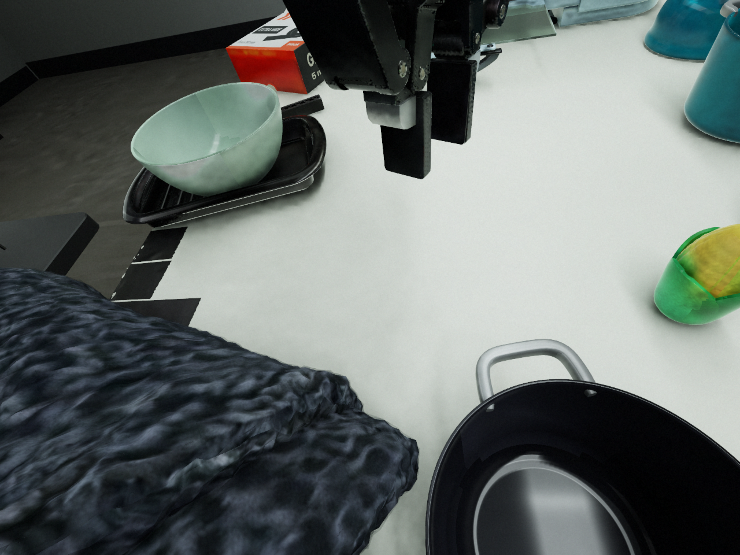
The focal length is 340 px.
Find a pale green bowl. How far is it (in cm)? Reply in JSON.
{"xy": [189, 128], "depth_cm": 43.4}
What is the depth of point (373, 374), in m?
0.248
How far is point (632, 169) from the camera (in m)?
0.324
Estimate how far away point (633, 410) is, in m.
0.143
